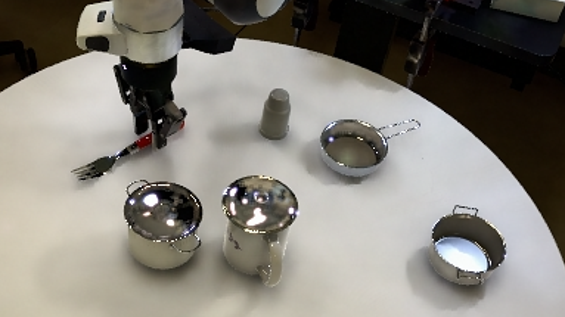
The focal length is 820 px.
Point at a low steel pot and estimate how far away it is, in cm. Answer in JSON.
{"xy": [465, 235], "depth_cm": 114.4}
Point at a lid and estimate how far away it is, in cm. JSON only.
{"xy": [157, 205], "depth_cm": 102.7}
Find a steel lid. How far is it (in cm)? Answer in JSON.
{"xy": [260, 208], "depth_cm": 100.4}
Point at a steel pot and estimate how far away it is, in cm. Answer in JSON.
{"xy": [174, 258], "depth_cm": 105.2}
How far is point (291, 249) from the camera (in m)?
1.107
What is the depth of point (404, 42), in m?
2.565
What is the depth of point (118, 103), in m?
1.242
